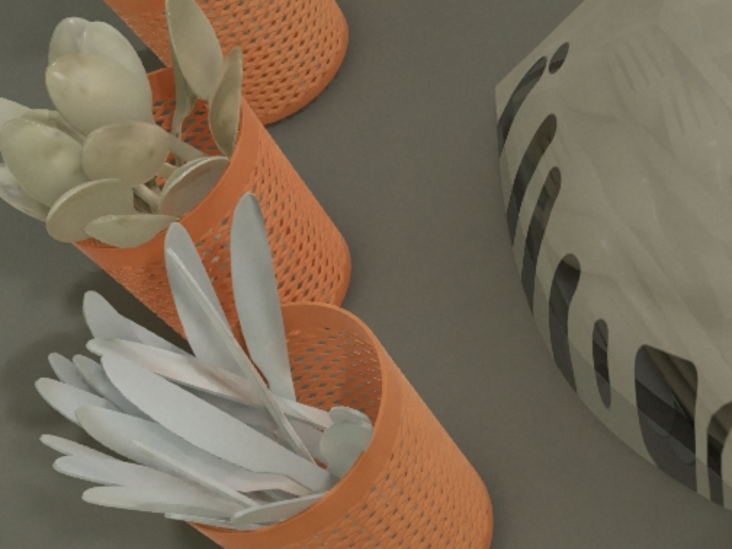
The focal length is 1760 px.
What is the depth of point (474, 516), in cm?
66.0
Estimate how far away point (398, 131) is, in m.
0.818
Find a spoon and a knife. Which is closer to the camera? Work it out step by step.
Spoon: pixel (186, 34), depth ≈ 68.6 cm
Knife: pixel (125, 375), depth ≈ 60.2 cm
Compare the depths: 60.2 < 68.6
Closer: knife
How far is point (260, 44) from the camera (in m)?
0.814
